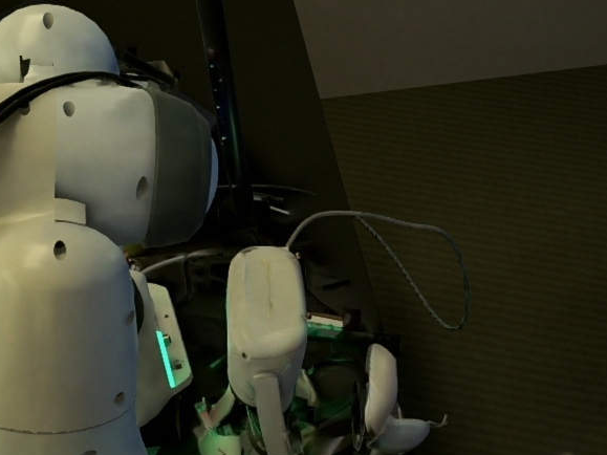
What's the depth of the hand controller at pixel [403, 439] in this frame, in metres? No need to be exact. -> 1.3
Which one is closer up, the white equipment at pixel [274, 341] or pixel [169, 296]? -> white equipment at pixel [274, 341]
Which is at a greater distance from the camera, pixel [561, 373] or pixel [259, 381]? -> pixel [561, 373]
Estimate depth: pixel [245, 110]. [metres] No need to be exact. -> 1.8
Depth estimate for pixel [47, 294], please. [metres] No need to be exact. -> 0.7
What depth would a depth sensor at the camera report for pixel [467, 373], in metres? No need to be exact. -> 2.5
